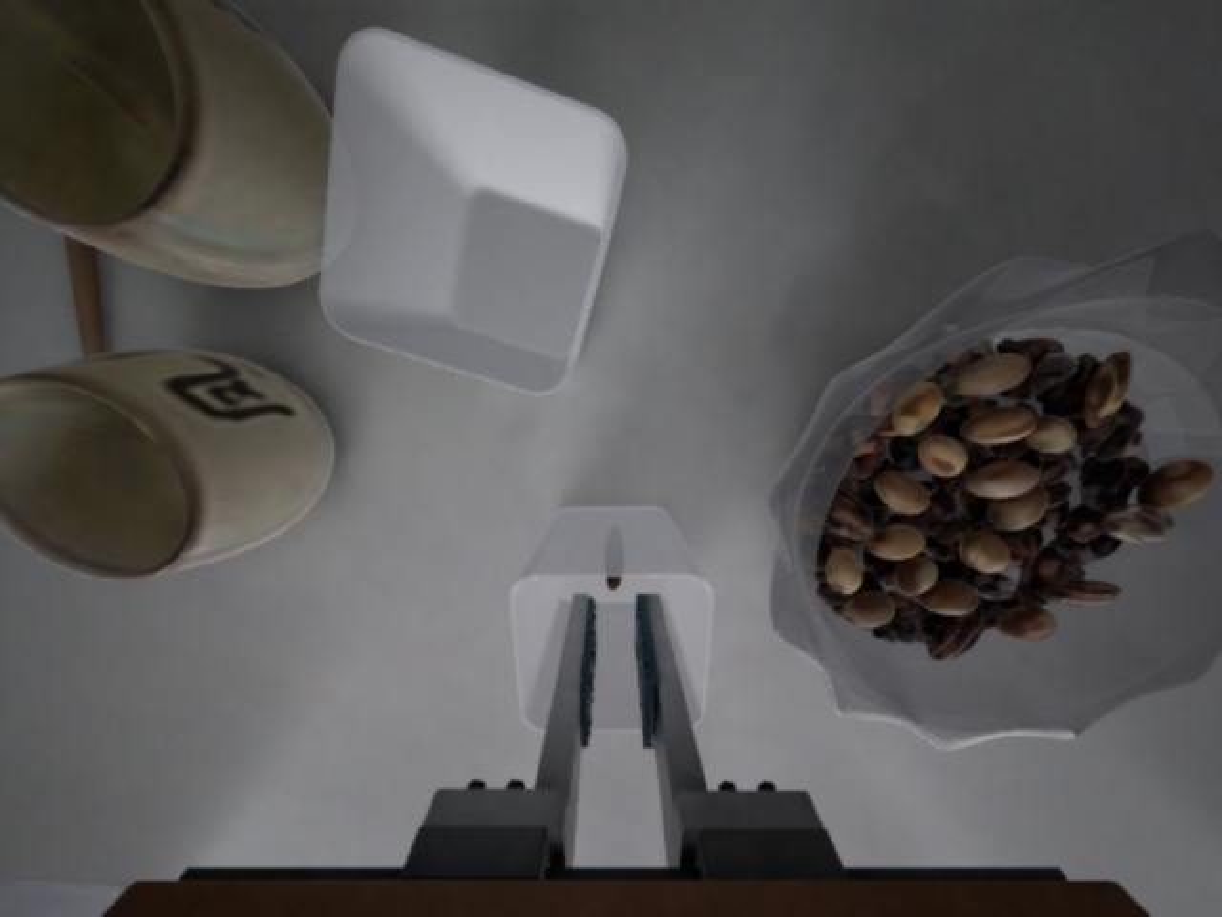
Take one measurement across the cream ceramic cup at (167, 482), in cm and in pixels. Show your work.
Physical size ≈ 7.2 cm
Endpoints: (167, 347), (167, 572)
Size in the image = 572 - 347 = 225 px
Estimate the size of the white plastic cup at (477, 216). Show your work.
Physical size ≈ 6.6 cm
Endpoints: (328, 171), (605, 256)
Size in the image = sqrt((605 - 328)^2 + (256 - 171)^2) = 290 px
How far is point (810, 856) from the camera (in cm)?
6.3
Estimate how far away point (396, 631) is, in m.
0.196
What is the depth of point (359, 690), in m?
0.207
